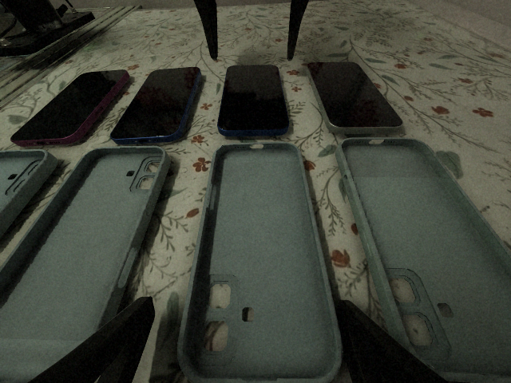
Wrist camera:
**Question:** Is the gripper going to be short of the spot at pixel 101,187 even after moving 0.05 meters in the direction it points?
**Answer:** Yes

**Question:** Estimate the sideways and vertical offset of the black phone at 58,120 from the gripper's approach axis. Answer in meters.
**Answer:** 0.20 meters left / 0.09 meters up

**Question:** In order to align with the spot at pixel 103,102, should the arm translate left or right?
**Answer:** Left

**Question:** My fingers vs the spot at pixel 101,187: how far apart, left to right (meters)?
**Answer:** 0.12 meters left

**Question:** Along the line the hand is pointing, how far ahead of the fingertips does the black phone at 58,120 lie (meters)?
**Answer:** 0.15 meters

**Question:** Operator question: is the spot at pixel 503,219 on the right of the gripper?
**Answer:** Yes

